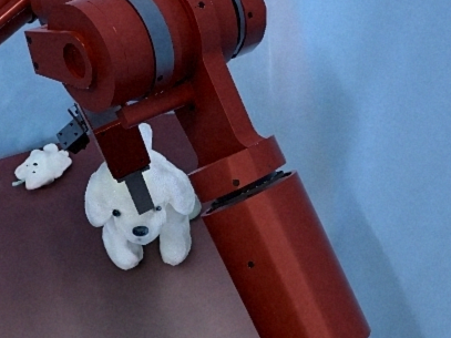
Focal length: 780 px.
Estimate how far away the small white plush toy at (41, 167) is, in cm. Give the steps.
Physical span ≈ 7.2 cm
Edges: (25, 187), (58, 149)
Span in pixels = √((58 − 25)² + (187 − 149)²) = 50 px
Distance = focal length × physical span ÷ span in pixels = 780 × 7.2 ÷ 50 = 112.3 cm
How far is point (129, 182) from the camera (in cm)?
85.7
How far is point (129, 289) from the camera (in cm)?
105.0
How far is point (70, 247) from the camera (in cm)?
107.1
